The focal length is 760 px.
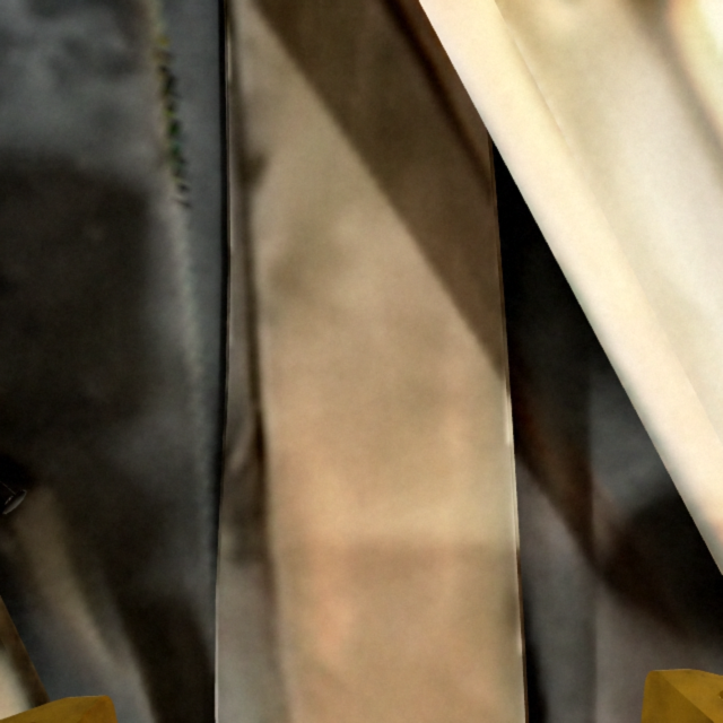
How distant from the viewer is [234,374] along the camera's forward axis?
0.411 ft

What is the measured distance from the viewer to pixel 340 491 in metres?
0.123

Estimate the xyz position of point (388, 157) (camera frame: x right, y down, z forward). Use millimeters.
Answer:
(4, -33, 121)

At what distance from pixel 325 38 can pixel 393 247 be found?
3.5 cm

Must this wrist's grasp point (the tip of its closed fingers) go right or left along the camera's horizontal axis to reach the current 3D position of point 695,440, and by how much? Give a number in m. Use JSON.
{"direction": "right", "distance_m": 0.040}

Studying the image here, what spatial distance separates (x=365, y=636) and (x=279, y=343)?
5.0 cm

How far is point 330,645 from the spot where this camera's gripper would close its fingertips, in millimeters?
33

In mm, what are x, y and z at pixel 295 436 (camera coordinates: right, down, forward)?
(-11, 12, 124)

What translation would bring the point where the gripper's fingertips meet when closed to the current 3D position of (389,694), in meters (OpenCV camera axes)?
(0.002, 0.011, 0.032)

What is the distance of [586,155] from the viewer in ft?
0.335

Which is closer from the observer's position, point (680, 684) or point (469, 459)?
point (680, 684)

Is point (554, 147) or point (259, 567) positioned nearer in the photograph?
point (554, 147)

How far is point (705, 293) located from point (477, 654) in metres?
0.067

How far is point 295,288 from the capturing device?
0.404ft

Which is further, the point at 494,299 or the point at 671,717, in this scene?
the point at 494,299

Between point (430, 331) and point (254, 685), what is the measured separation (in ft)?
0.215

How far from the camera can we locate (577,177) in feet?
0.299

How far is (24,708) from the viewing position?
11.8 cm

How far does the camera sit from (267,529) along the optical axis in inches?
4.92

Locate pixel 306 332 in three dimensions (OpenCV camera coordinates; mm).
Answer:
(-9, -5, 123)

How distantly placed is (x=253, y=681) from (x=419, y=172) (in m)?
0.088

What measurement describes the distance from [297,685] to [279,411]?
0.045 m

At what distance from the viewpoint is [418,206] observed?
4.76 inches

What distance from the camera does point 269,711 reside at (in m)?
0.126
